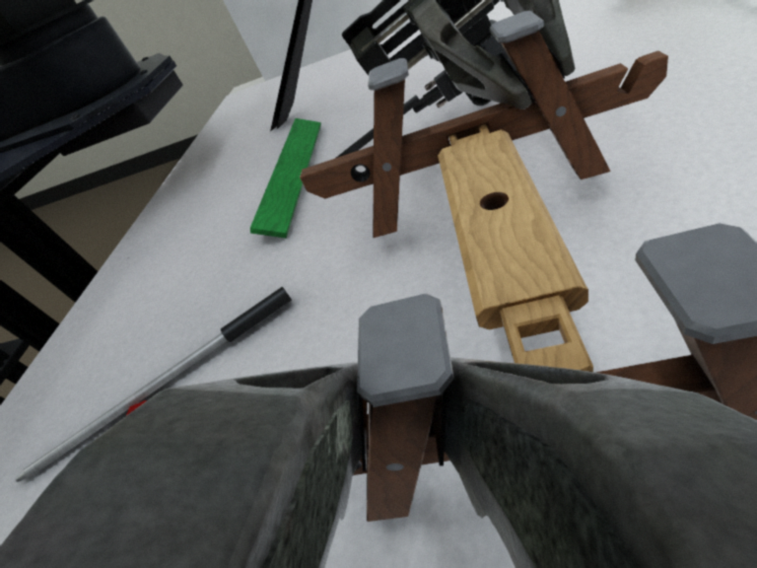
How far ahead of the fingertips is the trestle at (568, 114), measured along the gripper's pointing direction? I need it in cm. About 12.1 centimetres
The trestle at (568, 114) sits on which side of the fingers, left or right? Right
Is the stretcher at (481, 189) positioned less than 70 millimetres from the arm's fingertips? No
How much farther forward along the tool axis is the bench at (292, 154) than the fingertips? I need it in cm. About 31.6 centimetres
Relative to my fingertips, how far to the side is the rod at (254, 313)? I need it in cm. Left: 8.2 centimetres
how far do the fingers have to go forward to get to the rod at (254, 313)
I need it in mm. About 151 millimetres
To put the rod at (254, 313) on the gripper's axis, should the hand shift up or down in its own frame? Down
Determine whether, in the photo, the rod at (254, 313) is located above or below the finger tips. Above
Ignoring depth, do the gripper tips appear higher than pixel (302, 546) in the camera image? Yes
